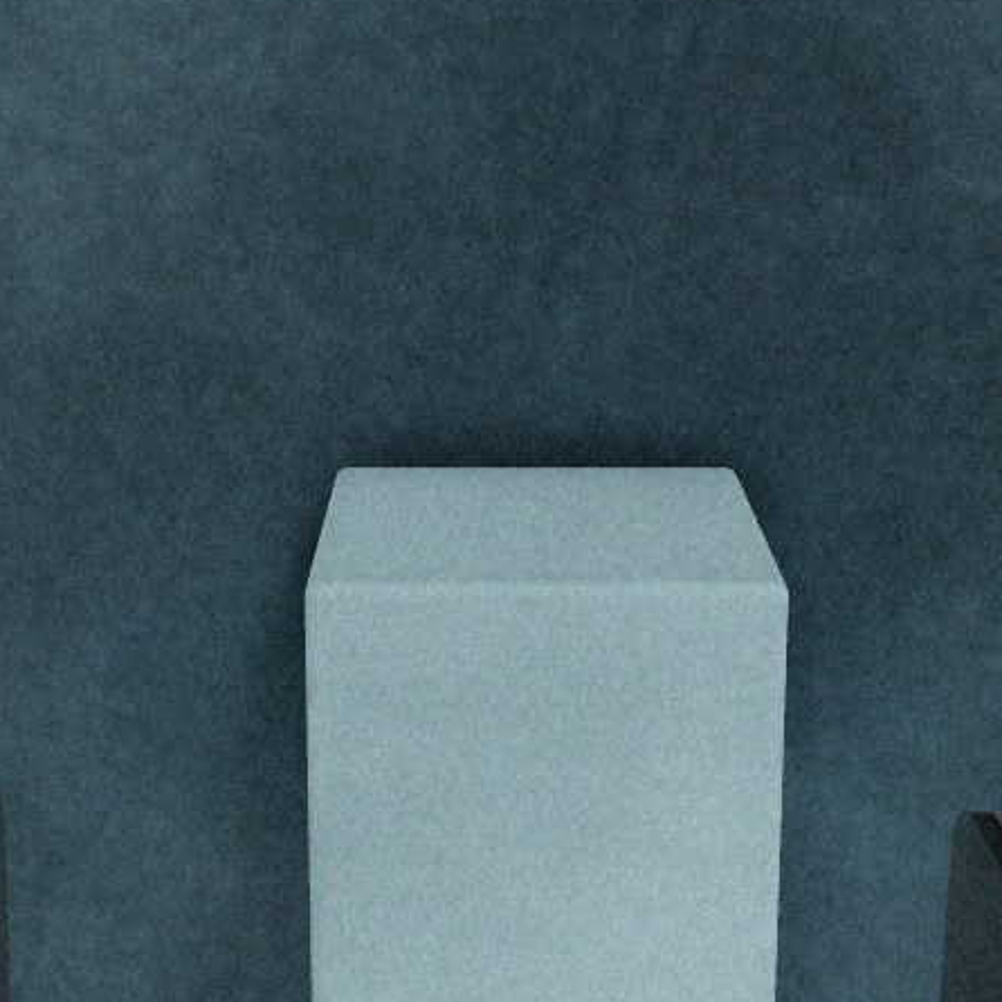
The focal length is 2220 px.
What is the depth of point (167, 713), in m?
0.206
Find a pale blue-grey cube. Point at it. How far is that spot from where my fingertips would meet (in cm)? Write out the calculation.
Where the fingertips would meet: at (476, 936), depth ≈ 15.1 cm
Pale blue-grey cube: at (596, 861), depth ≈ 17.0 cm
Forward = object depth - fingertip depth = 17.0 - 15.1 = 1.9 cm
Right of the fingertips ≈ 0.9 cm
Down from the fingertips ≈ -0.1 cm
Straight-line distance = √(forward² + right² + down²) = √(1.9² + 0.9² + (-0.1)²) = 2.1 cm
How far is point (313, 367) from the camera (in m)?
0.199
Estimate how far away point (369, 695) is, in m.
0.167
